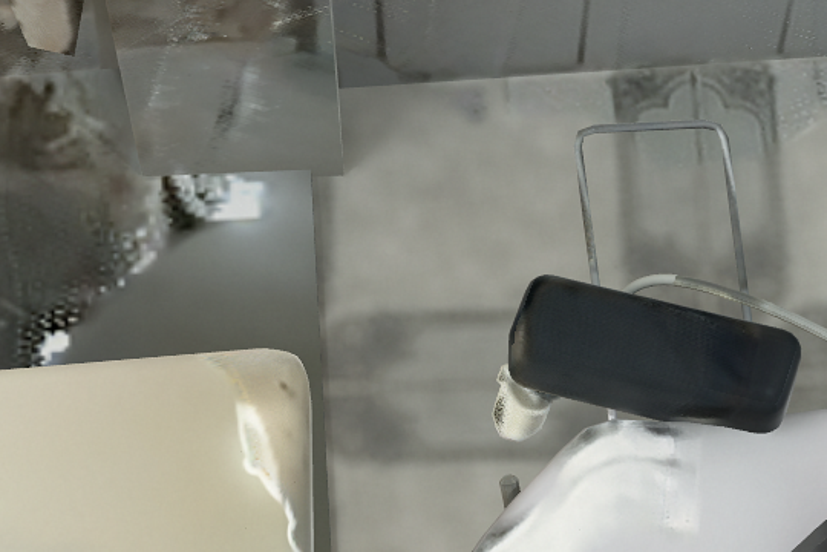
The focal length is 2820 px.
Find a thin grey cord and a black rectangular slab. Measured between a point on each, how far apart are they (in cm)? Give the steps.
Thin grey cord: pixel (715, 289), depth ≈ 120.9 cm
Black rectangular slab: pixel (581, 321), depth ≈ 121.4 cm
Difference in the image plane ≈ 5.9 cm
Depth difference = 121.4 - 120.9 = 0.5 cm
Straight-line distance = sqrt(difference in the image plane^2 + depth difference^2) = sqrt(5.9^2 + 0.5^2) = 5.9 cm
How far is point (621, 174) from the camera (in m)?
2.338
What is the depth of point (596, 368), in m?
1.209
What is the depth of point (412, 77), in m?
2.379
